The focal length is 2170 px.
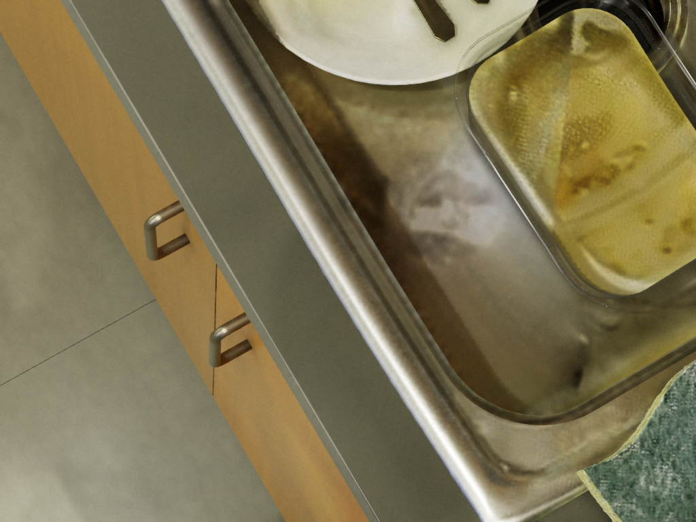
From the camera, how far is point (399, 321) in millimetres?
1251

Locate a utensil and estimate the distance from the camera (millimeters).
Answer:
(436, 18), 1412 millimeters

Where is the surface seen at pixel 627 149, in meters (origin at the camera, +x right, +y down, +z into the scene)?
(0.178, -0.071, 1.382)

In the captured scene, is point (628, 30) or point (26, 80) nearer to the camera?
point (628, 30)

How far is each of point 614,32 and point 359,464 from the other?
352mm

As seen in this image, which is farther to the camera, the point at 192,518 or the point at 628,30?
the point at 192,518

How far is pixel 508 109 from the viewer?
1.381 m

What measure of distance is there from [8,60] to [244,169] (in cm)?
95.3

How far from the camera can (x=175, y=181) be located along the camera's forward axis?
127.2 cm

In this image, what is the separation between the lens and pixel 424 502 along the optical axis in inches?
48.43

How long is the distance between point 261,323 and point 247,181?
3.35 inches

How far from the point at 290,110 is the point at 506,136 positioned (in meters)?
0.167

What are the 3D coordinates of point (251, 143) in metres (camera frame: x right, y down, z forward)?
(-0.056, -0.069, 1.269)

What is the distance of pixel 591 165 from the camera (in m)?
1.377

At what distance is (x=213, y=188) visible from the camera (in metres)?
1.265

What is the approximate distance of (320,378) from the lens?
124.3 centimetres

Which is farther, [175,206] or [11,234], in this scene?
[11,234]

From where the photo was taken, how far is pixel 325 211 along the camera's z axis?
4.143 feet
